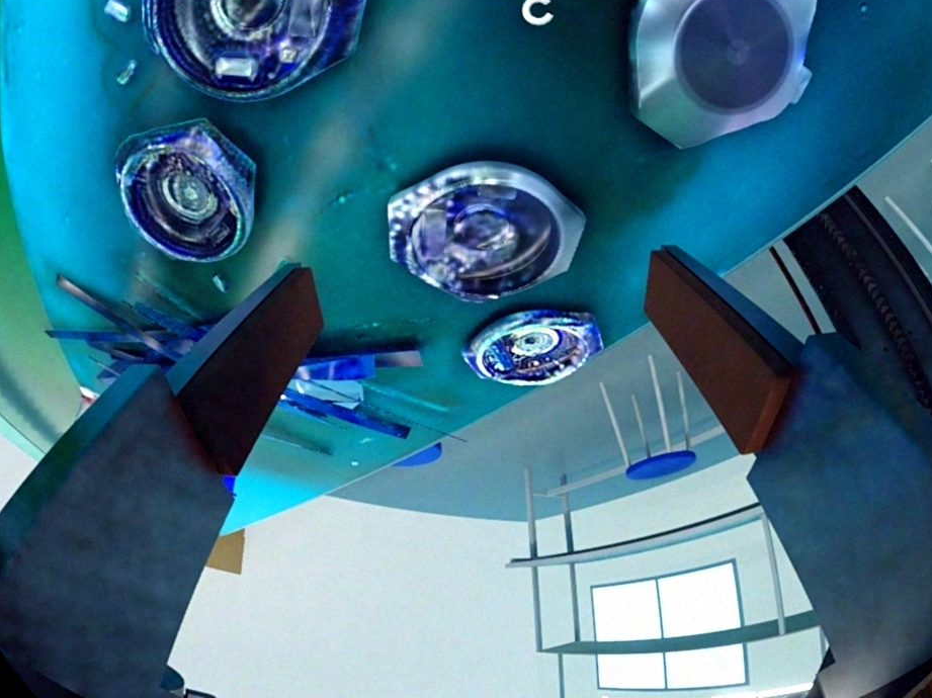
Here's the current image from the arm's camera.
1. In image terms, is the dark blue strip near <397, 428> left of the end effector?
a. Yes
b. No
a
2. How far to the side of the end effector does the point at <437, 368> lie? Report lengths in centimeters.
left 2.0 cm
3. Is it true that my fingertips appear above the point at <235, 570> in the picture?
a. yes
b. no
a
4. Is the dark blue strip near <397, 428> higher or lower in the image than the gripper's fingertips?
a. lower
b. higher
a
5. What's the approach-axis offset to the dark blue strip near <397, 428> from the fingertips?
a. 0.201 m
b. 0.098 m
b
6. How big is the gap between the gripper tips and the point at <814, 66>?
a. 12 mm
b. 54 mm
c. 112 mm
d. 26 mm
c
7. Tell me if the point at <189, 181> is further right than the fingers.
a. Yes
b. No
b
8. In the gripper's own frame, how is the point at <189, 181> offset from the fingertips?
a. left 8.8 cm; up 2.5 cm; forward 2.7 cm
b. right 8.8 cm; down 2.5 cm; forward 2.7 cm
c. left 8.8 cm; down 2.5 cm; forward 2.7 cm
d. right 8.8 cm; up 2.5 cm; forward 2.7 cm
a
